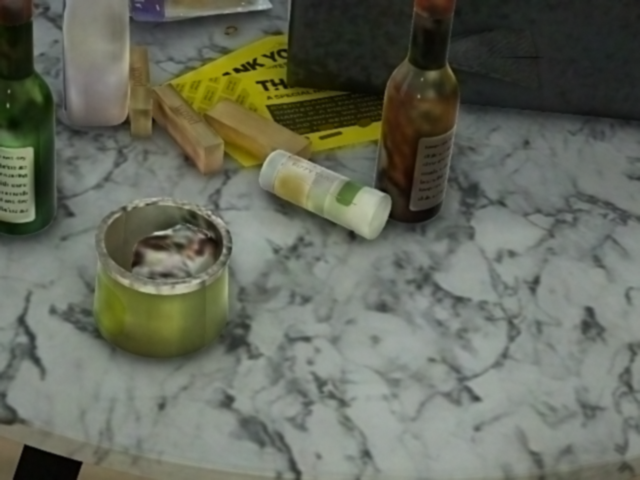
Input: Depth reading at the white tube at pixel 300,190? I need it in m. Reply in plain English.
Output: That's 1.24 metres.
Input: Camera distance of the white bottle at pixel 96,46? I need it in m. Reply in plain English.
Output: I'd say 1.25 metres.
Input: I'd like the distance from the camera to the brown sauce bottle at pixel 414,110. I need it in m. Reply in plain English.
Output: Maybe 1.20 metres.
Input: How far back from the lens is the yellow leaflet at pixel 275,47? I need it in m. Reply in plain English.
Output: Its depth is about 1.40 metres.
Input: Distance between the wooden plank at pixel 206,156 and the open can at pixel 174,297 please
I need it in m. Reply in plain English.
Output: approx 0.18 metres
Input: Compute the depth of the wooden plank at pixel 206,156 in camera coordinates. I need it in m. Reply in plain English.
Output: Depth: 1.27 metres.
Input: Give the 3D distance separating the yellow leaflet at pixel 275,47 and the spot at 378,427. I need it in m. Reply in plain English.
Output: ~0.39 metres
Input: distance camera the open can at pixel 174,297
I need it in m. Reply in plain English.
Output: It's about 1.11 metres away.
